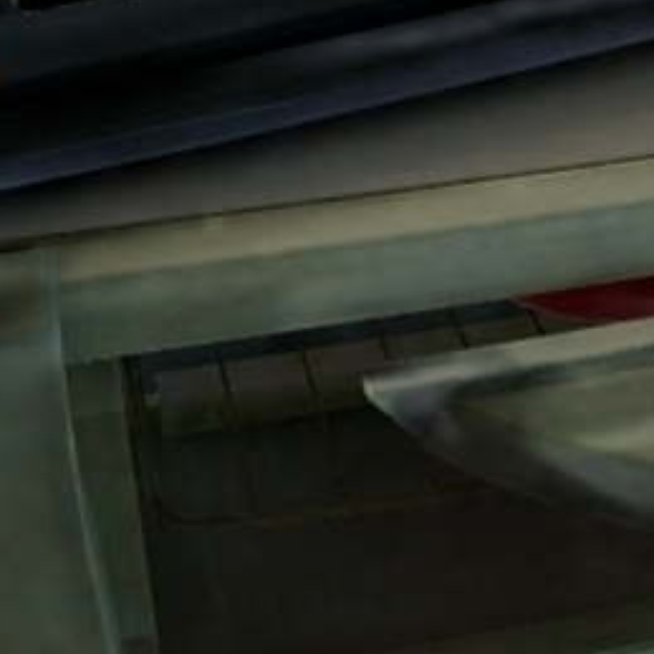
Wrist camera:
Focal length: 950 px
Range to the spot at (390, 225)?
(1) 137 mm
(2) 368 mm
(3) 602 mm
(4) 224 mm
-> (1)
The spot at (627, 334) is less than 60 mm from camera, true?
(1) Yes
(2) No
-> (2)
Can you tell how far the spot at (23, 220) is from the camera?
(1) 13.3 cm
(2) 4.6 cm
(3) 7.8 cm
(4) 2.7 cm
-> (1)
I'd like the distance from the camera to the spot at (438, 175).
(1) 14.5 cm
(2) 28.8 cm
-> (1)
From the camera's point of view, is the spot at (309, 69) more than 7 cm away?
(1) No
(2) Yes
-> (2)
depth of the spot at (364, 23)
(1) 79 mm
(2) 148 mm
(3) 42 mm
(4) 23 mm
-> (2)
